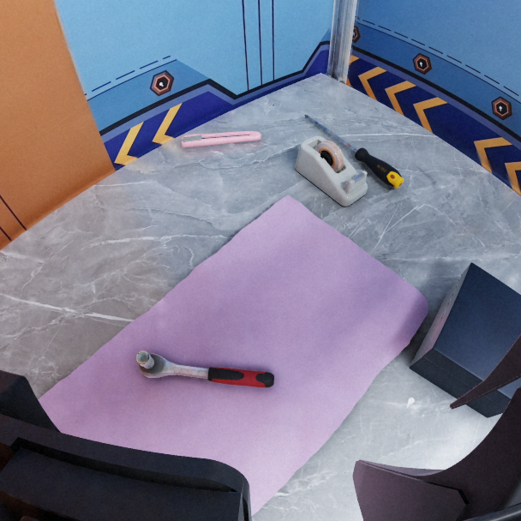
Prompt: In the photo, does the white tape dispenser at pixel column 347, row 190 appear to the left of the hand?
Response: nope

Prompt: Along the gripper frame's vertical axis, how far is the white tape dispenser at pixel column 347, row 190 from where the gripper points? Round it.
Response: up: 0.10 metres

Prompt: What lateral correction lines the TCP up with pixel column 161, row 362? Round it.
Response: left: 0.13 metres

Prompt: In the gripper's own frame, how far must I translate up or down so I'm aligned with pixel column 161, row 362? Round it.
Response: down: 0.08 metres

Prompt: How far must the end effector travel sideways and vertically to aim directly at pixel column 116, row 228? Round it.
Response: left: 0.25 metres, up: 0.05 metres

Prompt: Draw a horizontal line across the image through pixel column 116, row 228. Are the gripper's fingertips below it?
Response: yep

